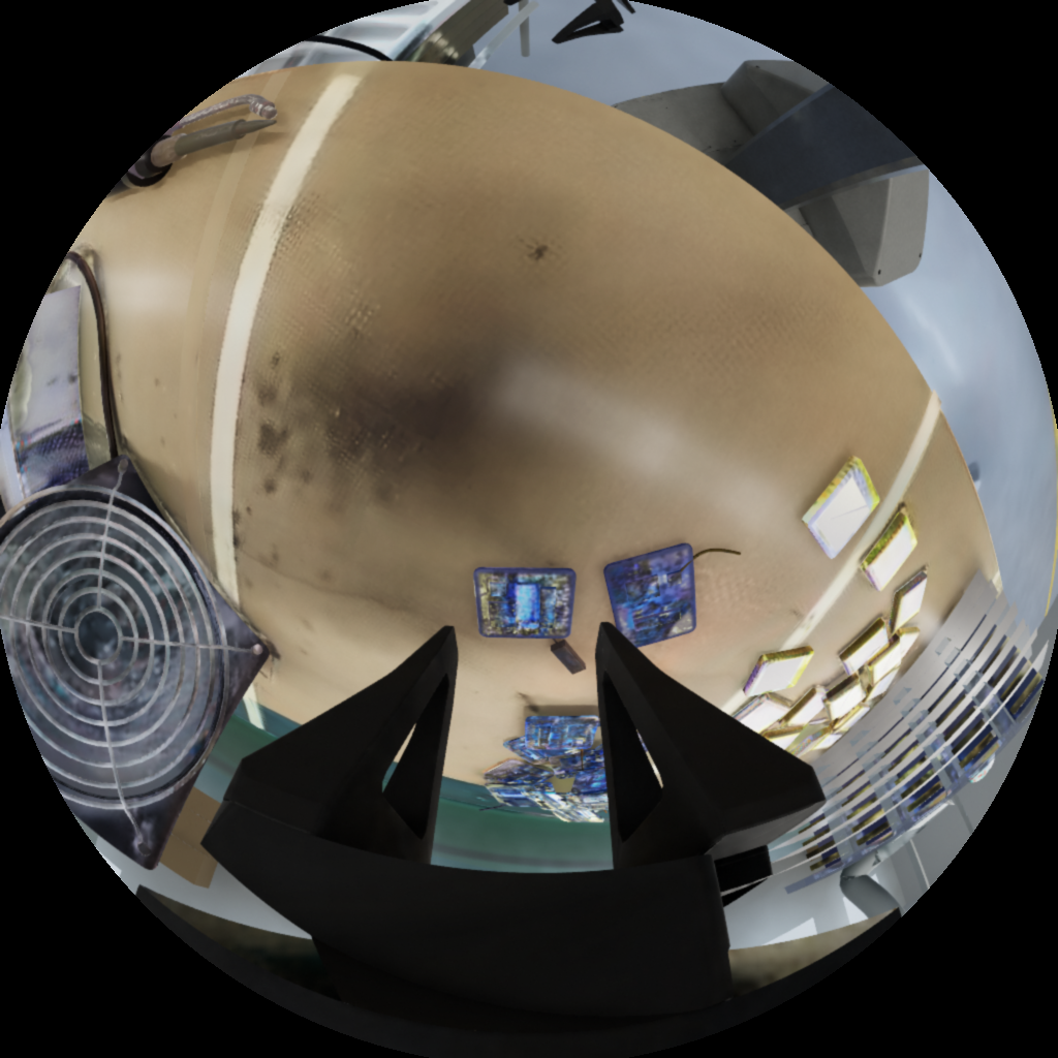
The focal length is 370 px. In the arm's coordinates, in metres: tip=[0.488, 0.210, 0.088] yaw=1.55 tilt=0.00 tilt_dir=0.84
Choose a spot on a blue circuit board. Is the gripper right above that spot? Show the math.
Blue circuit board: at (539, 614)
Going straight down, the gripper lands at: (527, 612)
Offset right in the picture ≈ 0.004 m
Offset up in the picture ≈ 0.000 m
Picture right, in the arm's axes = (cos(yaw), sin(yaw)) = (cos(1.55), sin(1.55)) = (0.021, 1.000)
Picture up, in the arm's axes = (-sin(yaw), cos(yaw)) = (-1.000, 0.021)
Move = offset right × picture right + offset up × picture up = 0.004 × (0.021, 1.000) + 0.000 × (-1.000, 0.021) = (0.000, 0.004) m
New position = tip + move = (0.488, 0.210) + (0.000, 0.004) = (0.488, 0.214) m
Length of the move = √(0.000² + 0.004²) = 0.004 m
Lined up (within 0.02 m)? 0.004 < 0.02, so yes
